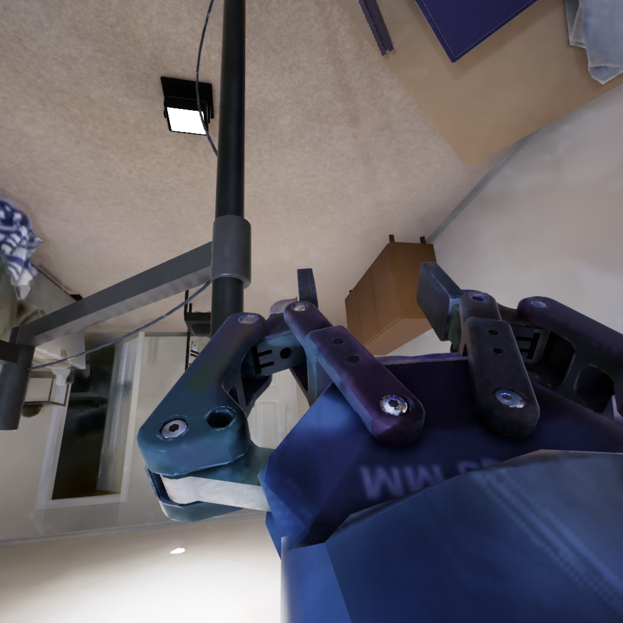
Along the optical axis, the point at 451,37 is offset behind the point at 560,396 by 504 mm.
The scene depth at the point at 303,269 is 161 mm.
The nearer to the camera, of the point at 280,6 and the point at 599,264, is the point at 280,6.
Between the point at 288,561 and the point at 606,202, the one more in the foreground is the point at 288,561.
